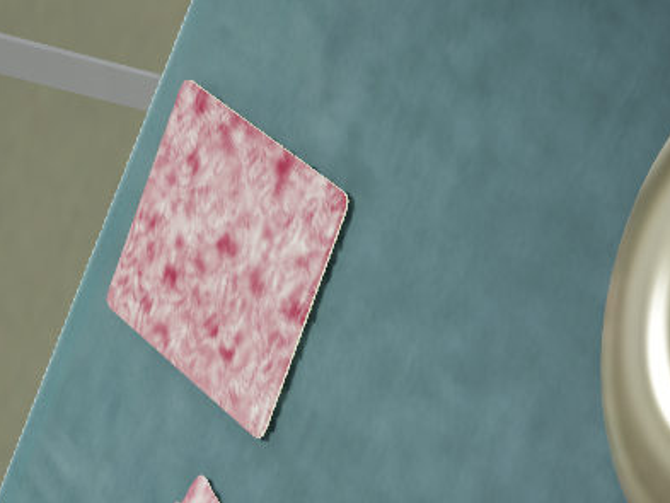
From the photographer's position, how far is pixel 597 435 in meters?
0.708

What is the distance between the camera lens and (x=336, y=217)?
79.9 centimetres

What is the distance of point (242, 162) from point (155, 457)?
6.9cm

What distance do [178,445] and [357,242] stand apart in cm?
7.6

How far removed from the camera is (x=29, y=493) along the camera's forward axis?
0.895 metres

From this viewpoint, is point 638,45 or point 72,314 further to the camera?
point 72,314

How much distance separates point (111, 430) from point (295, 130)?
91mm

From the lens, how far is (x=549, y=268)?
2.402 ft

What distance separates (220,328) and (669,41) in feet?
0.515

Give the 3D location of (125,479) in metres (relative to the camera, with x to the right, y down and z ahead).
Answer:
(-0.048, 0.052, 0.858)

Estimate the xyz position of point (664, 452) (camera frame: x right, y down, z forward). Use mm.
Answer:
(53, 33, 615)

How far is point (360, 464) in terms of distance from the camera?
77.5cm

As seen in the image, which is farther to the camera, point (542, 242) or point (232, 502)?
point (232, 502)

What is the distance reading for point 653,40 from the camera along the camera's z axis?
0.718m

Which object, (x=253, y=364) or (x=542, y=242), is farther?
(x=253, y=364)

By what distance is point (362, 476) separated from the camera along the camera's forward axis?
774 mm

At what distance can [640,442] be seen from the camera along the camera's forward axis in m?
0.621
